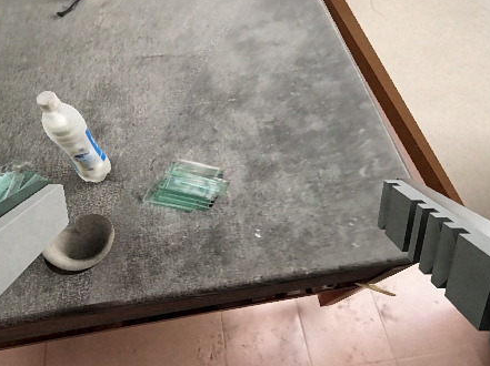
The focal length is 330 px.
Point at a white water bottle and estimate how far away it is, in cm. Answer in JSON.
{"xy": [97, 165], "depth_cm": 61.3}
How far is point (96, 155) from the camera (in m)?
0.600
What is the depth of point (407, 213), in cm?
6.9
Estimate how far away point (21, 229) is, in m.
0.064
